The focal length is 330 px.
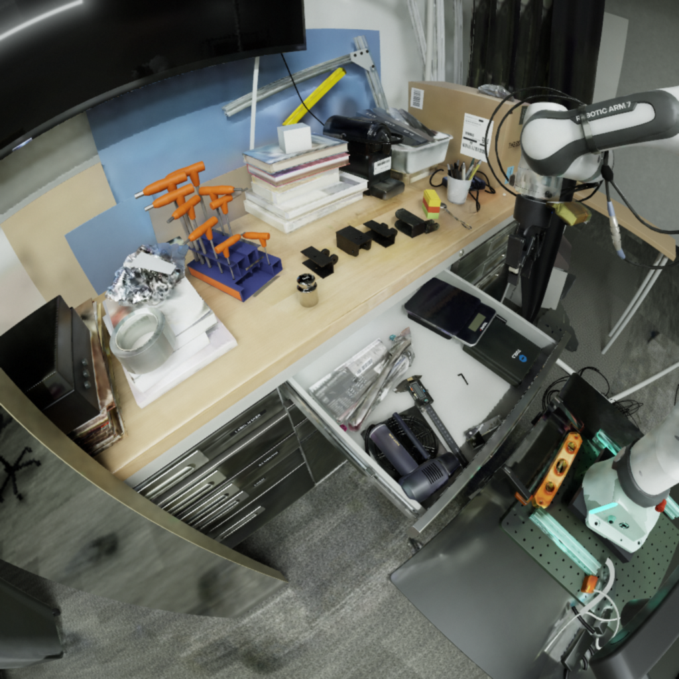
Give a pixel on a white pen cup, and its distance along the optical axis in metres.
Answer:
(459, 190), 0.862 metres

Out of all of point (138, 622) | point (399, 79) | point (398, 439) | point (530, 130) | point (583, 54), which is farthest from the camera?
point (399, 79)

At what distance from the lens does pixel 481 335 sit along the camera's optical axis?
724 mm

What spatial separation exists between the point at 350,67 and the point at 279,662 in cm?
237.7

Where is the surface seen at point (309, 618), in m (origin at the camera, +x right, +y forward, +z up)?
(-0.110, 0.935, -1.044)

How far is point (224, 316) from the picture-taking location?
0.631 m

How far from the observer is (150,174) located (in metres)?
0.879

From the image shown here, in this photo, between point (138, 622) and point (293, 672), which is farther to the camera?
point (138, 622)

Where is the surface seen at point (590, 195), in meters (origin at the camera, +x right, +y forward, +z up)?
(0.518, 0.506, 0.297)

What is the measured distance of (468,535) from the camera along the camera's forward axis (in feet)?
1.702

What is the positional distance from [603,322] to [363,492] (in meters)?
1.970

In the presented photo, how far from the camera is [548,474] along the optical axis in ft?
1.799

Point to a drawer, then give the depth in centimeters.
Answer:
(220, 465), 60.4 centimeters

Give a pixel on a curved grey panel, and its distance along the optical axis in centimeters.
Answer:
(43, 520), 29.1 centimeters

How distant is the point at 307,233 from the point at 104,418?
62.1cm

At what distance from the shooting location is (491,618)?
0.405m

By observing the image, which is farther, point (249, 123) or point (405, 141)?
point (249, 123)

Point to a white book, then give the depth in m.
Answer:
(329, 197), 0.820 m

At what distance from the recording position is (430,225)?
777 millimetres

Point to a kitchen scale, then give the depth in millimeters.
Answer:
[460, 317], 754 millimeters

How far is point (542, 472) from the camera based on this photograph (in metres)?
0.568

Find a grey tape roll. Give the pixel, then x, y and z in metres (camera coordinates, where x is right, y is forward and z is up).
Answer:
[152, 361], at (-0.281, 0.447, -0.032)

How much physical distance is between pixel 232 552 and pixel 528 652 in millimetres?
742
